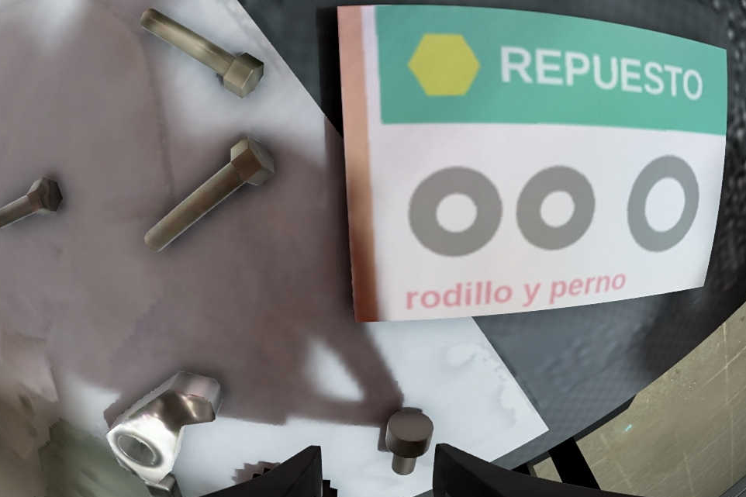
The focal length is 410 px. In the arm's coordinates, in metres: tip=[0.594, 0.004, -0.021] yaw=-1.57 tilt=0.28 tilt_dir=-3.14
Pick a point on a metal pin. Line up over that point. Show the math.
Metal pin: at (405, 436)
Where the gripper would land: (376, 420)
Gap right in the picture ≈ 0.008 m
Gap up in the picture ≈ 0.004 m
Picture right, in the arm's axes = (cos(yaw), sin(yaw)) = (cos(-1.57), sin(-1.57)) = (0.001, -1.000)
Picture up, in the arm's axes = (-sin(yaw), cos(yaw)) = (1.000, 0.001)
Move = gap right · picture right + gap up · picture up = 0.008 · (0.001, -1.000) + 0.004 · (1.000, 0.001) = (0.004, -0.008) m
Target = tip + move = (0.594, 0.004) + (0.004, -0.008) = (0.598, -0.004) m
Length of the move = √(0.004² + (-0.008)²) = 0.009 m
Lined up before the move (within 0.02 m)? 0.009 < 0.02, so yes
